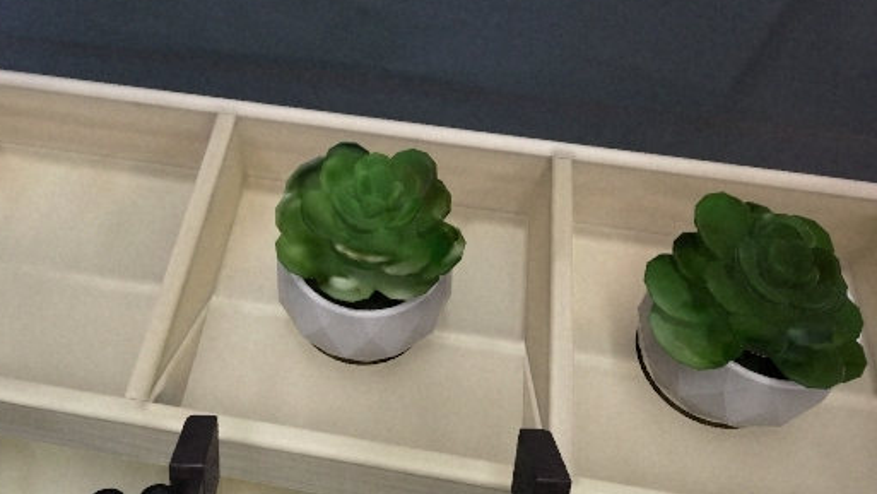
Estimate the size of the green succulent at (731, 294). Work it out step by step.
Physical span ≈ 7.8 cm
Edge pixels: (695, 204), (784, 423)
Span in the image = √((784 − 695)² + (423 − 204)²) = 236 px
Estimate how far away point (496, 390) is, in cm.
27.7
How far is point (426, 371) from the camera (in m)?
0.281
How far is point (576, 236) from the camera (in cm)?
31.4
